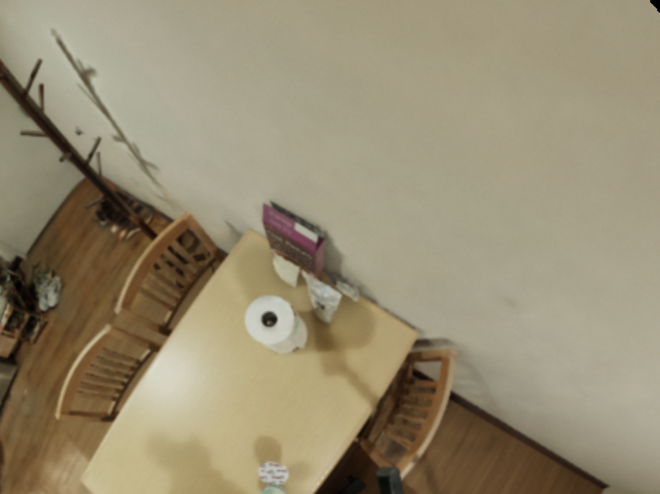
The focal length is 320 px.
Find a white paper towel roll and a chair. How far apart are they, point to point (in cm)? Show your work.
White paper towel roll: at (293, 330), depth ≈ 81.8 cm
Chair: at (79, 373), depth ≈ 101.3 cm
Gap in the image plane ≈ 86.5 cm
Depth gap = 101.3 - 81.8 = 19.5 cm
Distance = √(gap in the image plane² + depth gap²) = √(86.5² + 19.5²) = 88.7 cm
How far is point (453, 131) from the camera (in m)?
0.35
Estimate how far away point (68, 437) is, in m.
1.73
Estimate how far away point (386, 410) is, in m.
1.71
